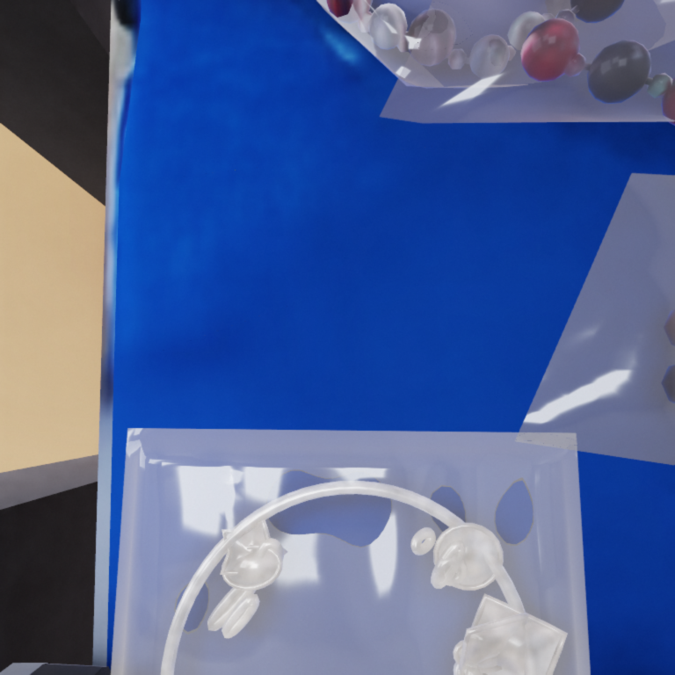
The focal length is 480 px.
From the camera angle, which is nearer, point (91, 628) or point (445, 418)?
point (445, 418)

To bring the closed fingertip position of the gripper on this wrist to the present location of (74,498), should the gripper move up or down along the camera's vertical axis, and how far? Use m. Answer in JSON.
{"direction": "down", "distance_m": 0.038}

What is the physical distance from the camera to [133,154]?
9.3 centimetres

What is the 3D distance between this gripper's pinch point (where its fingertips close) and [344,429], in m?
0.04

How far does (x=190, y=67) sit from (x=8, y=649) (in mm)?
277

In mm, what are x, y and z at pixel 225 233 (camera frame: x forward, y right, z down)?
(90, -21, -19)

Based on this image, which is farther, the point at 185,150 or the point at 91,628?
the point at 91,628

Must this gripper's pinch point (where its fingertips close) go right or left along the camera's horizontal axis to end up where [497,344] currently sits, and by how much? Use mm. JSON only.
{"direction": "right", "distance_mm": 26}

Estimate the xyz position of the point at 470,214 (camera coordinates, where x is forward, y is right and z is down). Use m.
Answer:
(0.088, 0.024, -0.023)

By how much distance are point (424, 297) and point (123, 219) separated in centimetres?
5.8

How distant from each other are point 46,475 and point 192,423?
14.30 inches

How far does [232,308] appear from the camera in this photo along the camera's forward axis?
0.09 meters

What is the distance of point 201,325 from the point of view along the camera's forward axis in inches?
3.44

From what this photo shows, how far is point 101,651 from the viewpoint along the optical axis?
81mm

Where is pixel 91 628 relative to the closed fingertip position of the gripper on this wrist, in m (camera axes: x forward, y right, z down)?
(0.227, -0.157, 0.123)

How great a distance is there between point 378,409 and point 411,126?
0.05 meters

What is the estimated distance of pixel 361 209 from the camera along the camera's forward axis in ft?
0.29

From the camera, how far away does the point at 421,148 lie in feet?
0.30

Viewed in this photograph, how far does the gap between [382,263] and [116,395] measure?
53 mm

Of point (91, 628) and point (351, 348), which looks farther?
point (91, 628)

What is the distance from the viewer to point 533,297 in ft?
0.28

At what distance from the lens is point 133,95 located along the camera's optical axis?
0.310 feet

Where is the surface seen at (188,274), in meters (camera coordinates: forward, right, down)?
(0.089, -0.027, -0.012)

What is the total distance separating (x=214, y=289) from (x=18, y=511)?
0.23m

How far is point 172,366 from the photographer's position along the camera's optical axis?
0.284ft
